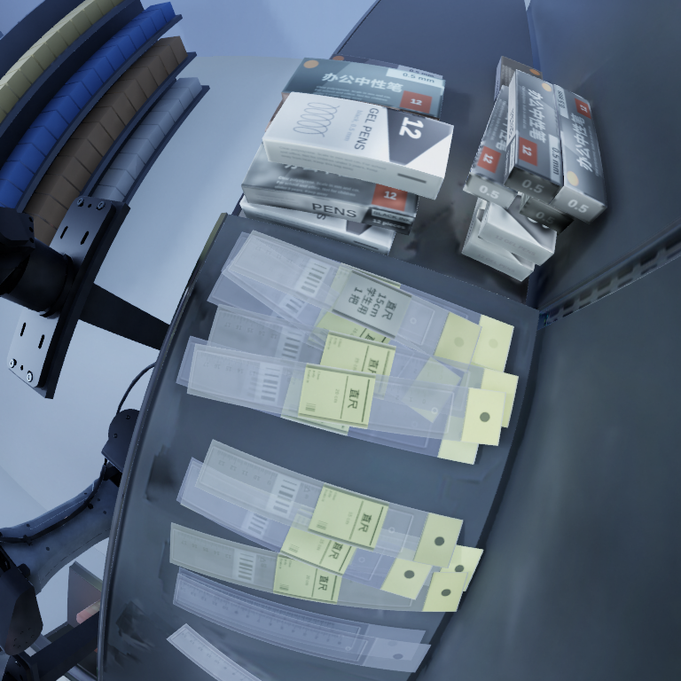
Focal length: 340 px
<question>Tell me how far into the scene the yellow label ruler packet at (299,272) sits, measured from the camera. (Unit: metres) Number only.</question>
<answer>0.270</answer>
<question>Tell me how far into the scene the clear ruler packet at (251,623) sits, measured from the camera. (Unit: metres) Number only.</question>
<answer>0.215</answer>
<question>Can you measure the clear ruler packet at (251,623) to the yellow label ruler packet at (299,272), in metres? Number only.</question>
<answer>0.301</answer>
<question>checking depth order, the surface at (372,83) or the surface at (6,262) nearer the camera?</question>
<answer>surface at (6,262)</answer>
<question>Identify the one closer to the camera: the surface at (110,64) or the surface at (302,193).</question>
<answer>surface at (302,193)</answer>
